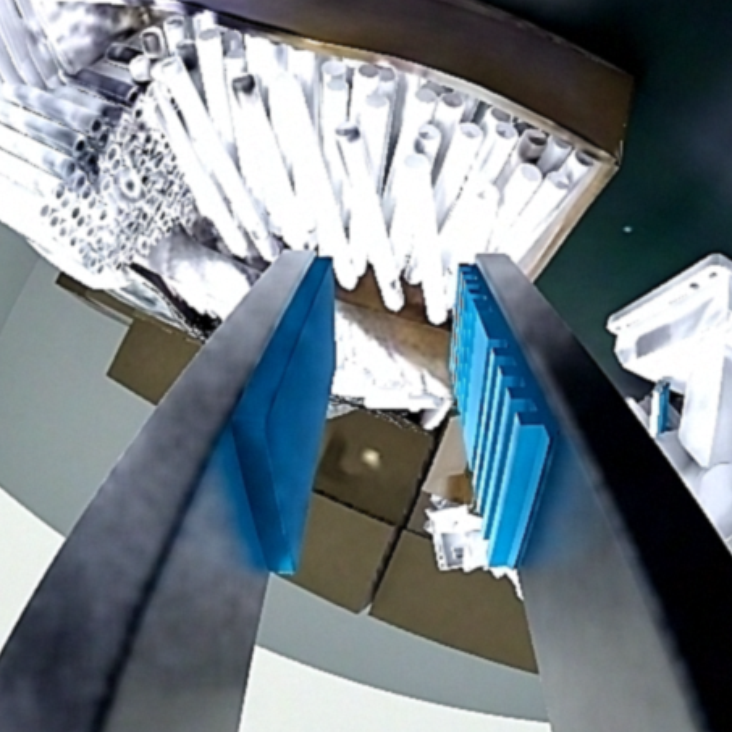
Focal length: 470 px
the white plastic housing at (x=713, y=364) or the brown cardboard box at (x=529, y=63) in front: the brown cardboard box
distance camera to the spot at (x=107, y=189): 19.4 centimetres
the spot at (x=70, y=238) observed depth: 19.6 centimetres
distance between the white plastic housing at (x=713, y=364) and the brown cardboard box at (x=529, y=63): 20.1 centimetres
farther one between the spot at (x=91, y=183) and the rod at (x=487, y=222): the spot at (x=91, y=183)
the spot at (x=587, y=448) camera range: 3.2 centimetres
